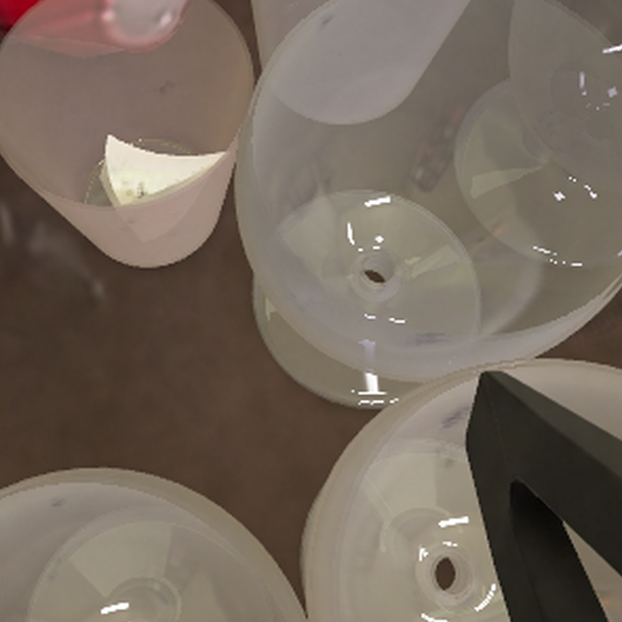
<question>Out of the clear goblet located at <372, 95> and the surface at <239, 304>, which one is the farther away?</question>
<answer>the surface at <239, 304></answer>
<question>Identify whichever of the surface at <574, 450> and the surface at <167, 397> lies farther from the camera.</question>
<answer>the surface at <167, 397></answer>
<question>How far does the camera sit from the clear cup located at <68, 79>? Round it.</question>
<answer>~0.21 m</answer>
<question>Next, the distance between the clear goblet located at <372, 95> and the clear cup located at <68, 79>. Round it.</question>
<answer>~0.08 m</answer>
